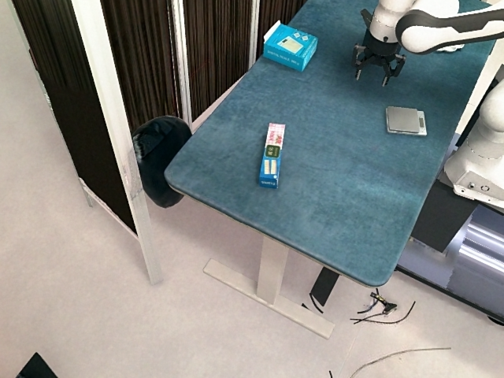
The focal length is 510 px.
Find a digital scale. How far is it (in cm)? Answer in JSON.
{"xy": [414, 124], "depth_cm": 164.3}
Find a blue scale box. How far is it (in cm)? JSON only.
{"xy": [290, 48], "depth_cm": 177.3}
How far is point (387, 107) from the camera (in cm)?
171.0
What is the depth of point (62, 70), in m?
1.44
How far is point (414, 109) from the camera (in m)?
1.68
